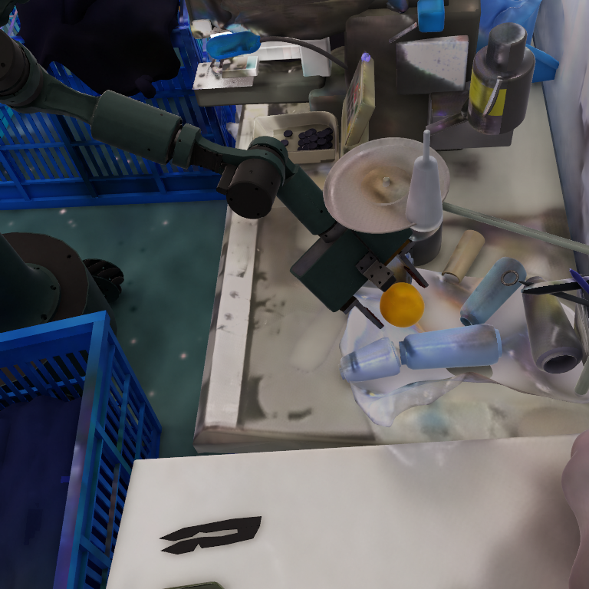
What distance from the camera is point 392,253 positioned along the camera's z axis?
0.93m

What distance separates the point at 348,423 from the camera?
92.3 cm

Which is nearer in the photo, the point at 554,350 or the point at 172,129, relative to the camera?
the point at 172,129

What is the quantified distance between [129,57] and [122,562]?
1228mm

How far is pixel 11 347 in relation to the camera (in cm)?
140.9

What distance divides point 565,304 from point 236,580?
0.57 m

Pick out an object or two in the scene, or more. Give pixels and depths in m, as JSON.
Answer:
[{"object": "cardboard core", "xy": [472, 248], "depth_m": 1.020}, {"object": "orange", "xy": [399, 303], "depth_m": 0.953}, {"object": "dark grey cylinder", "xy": [544, 319], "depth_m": 0.913}, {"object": "pale blue tapered cylinder", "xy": [363, 366], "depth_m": 0.922}, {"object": "blue crate", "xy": [147, 184], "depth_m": 2.177}]

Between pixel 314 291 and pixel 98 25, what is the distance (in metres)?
1.10

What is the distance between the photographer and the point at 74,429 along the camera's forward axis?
1.43 meters

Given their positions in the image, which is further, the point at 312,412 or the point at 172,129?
the point at 312,412

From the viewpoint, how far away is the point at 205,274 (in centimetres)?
203.9

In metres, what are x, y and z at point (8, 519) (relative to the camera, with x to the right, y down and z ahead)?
(-0.527, 0.415, 1.297)

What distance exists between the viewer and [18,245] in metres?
1.83

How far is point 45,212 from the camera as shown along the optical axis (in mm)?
2263

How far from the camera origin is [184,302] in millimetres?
1990

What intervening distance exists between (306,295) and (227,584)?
0.42 metres

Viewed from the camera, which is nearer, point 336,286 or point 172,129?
point 172,129

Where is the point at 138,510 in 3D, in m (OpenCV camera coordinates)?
(-0.191, 0.264, 0.860)
